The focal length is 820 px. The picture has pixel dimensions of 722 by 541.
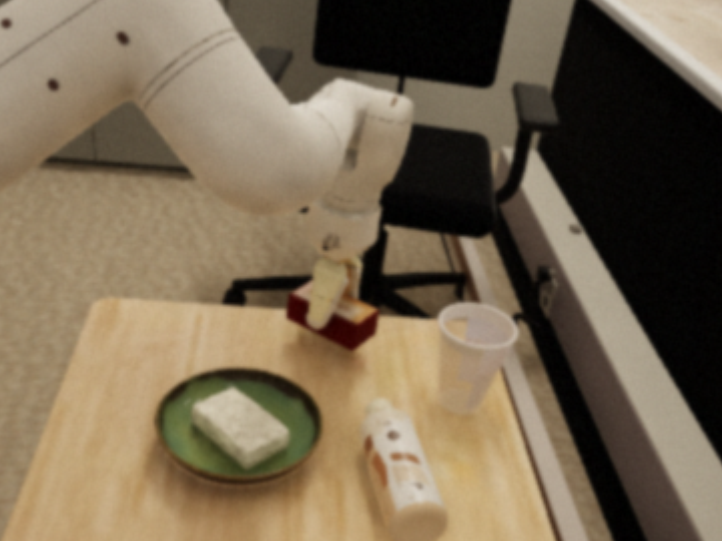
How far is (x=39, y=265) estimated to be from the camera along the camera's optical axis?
2.144 meters

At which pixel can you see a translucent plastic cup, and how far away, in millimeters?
(482,355), 1033 millimeters

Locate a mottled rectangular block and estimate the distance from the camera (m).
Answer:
[235, 419], 0.971 m

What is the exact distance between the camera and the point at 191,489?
3.041 ft

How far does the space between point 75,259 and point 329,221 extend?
133.8cm

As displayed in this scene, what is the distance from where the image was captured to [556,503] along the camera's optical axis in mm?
1450

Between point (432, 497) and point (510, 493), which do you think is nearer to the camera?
point (432, 497)

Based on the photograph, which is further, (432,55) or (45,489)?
(432,55)

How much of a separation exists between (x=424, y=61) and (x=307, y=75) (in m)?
0.666

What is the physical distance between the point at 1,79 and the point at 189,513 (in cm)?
50.6

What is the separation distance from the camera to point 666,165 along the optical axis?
5.854ft

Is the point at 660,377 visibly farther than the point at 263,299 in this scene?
No

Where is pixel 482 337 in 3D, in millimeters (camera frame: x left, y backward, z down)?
(-165, -1125, 93)

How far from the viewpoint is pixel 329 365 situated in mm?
1168

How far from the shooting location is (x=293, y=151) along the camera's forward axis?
678 mm

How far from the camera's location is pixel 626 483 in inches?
61.34

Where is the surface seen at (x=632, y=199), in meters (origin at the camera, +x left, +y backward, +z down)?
(-0.620, -1.933, -0.159)

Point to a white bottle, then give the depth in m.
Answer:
[410,521], 0.865 m

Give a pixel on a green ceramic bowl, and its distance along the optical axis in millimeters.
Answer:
(267, 391), 1055 millimeters

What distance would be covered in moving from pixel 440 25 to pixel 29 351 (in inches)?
46.82

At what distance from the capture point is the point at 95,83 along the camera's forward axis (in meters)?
0.642

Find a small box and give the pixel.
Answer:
[347, 313]
